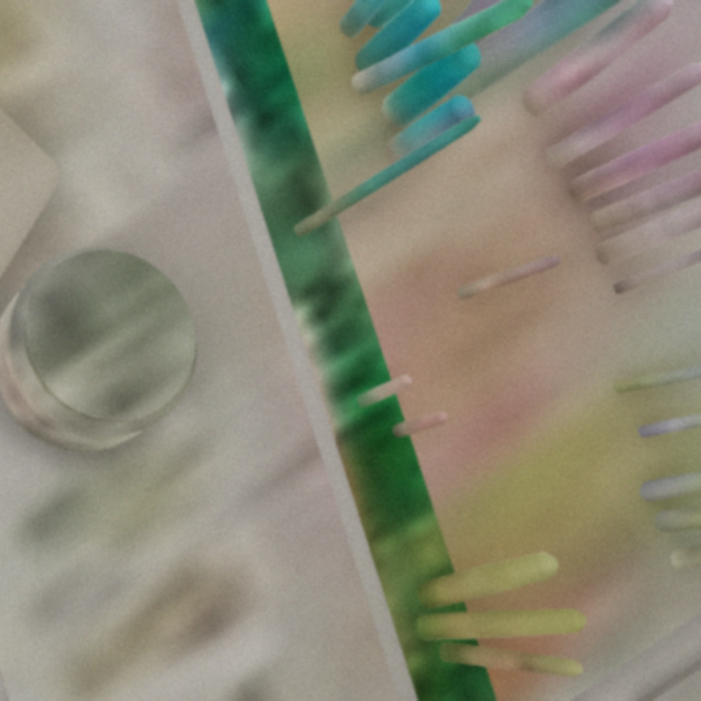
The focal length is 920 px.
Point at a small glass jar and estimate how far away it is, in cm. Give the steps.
Location: (109, 317)
Edge pixels: (19, 425), (167, 277)
Apparent size = √((167 − 19)² + (425 − 277)²) = 209 px
Physical size ≈ 6.1 cm
Distance = focal length × physical size ÷ apparent size = 920 × 6.1 ÷ 209 = 26.9 cm
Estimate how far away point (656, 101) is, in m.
0.338
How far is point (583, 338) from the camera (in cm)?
37.0
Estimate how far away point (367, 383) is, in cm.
32.6
